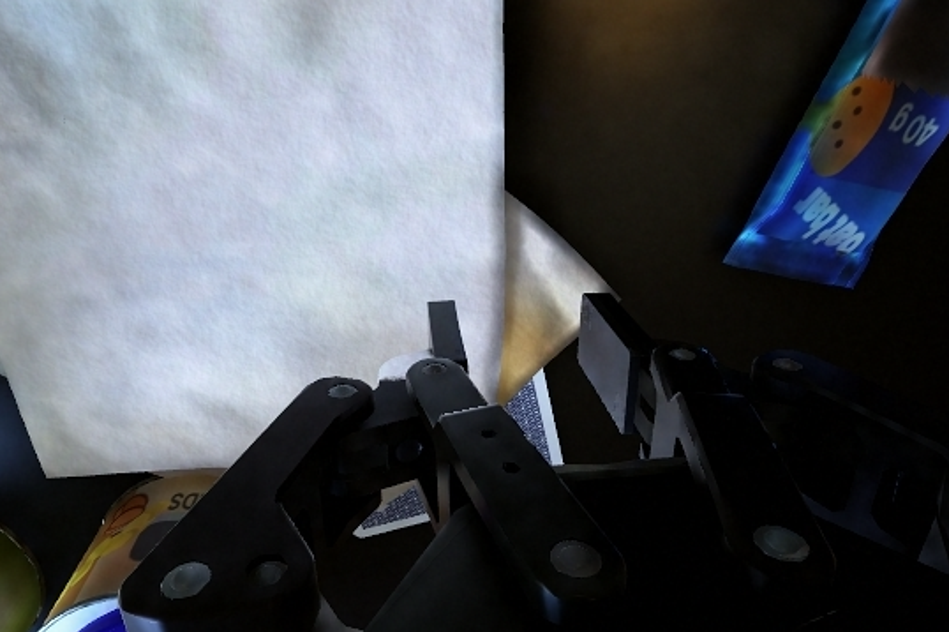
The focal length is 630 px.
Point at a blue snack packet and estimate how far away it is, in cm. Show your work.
Pixel: (831, 209)
Opposite edges: (810, 104), (924, 167)
Span in the image = sqrt((924 - 810)^2 + (167 - 104)^2) = 130 px
Actual span ≈ 4.0 cm
Depth = focal length * actual span / span in the image = 630 * 4.0 / 130 = 19.4 cm
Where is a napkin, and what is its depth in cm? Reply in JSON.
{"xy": [537, 283], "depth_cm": 21.4}
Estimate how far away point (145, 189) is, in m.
0.19
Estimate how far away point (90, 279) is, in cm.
20.0
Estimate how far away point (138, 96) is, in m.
0.18
